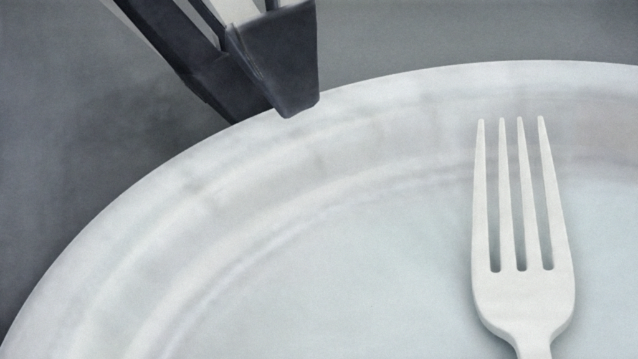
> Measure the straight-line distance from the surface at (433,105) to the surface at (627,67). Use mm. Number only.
58
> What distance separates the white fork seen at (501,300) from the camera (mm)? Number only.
369
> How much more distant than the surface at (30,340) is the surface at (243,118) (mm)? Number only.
76
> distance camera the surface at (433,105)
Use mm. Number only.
419
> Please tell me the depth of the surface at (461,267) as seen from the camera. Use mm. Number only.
387
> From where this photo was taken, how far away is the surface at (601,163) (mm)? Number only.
413
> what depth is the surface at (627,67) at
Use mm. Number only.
422
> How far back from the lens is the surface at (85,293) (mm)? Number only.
364
